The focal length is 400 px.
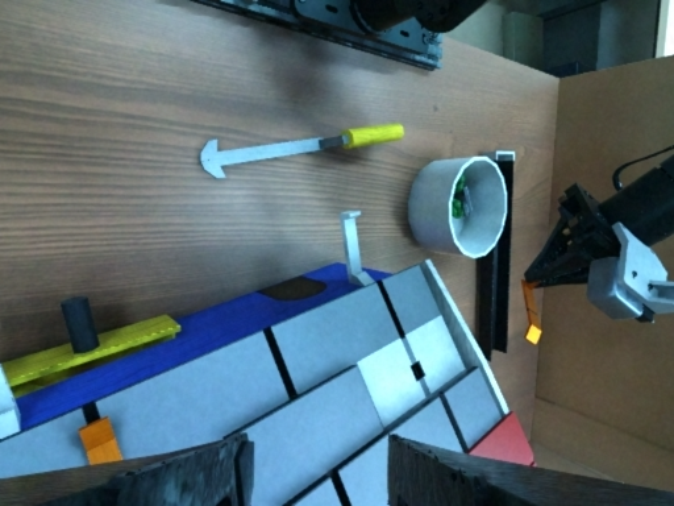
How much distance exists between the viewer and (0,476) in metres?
0.193

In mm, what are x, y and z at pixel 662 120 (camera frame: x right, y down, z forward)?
(569, -231, 695)

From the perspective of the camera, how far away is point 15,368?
0.968ft

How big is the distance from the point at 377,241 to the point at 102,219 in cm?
32.9

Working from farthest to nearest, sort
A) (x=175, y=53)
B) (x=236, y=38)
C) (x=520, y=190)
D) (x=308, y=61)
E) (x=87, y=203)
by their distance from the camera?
(x=520, y=190) → (x=308, y=61) → (x=236, y=38) → (x=175, y=53) → (x=87, y=203)

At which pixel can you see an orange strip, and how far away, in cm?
(535, 326), 39.6 cm

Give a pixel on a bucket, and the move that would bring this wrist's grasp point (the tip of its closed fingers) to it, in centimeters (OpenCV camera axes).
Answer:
(428,225), offset (13.1, -8.9, 45.5)

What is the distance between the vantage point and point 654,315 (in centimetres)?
73.0

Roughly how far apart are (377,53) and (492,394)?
415mm

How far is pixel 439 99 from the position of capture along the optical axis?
59.3cm

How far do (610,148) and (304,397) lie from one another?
0.787 m

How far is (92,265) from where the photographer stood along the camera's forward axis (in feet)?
1.119

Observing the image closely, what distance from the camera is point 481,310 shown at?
2.326 ft

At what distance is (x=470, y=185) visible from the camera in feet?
2.076

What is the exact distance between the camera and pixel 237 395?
259 mm

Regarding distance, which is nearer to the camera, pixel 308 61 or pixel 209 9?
pixel 209 9

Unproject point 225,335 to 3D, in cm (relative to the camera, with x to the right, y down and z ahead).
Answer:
(-9.3, 6.9, 33.3)

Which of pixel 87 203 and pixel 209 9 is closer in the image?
pixel 87 203

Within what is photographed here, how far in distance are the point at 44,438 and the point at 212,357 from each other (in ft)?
0.303
